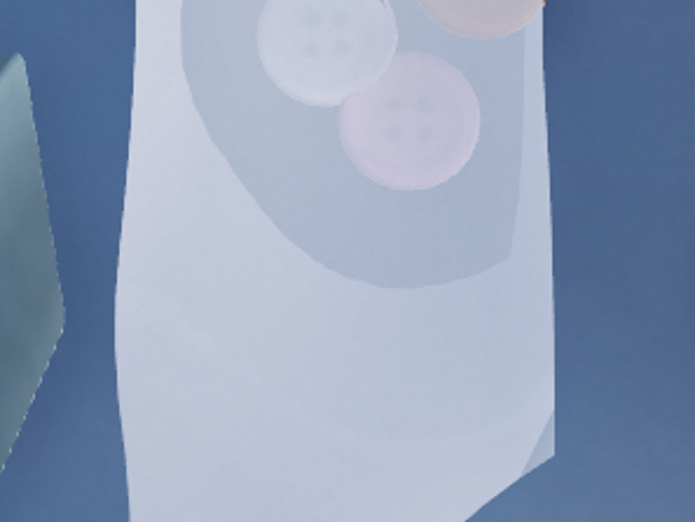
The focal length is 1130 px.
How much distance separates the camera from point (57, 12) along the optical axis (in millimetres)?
125

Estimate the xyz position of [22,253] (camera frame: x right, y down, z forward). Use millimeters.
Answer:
(-21, 0, 74)

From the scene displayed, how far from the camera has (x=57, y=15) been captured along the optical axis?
0.125 m

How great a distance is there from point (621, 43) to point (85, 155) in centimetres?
6.0

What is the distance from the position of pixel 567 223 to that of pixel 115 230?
0.157ft

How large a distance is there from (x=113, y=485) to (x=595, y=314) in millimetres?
53

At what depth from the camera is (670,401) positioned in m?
0.116

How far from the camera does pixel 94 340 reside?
0.388 feet

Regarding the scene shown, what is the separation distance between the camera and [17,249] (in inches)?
2.88

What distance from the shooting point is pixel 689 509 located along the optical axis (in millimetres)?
114

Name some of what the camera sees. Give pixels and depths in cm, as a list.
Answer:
- button packet (345,335): 10.9 cm

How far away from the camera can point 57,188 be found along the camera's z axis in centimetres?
12.1

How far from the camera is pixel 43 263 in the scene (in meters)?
0.079

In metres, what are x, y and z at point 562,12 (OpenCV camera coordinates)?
(0.024, -0.027, 0.124)
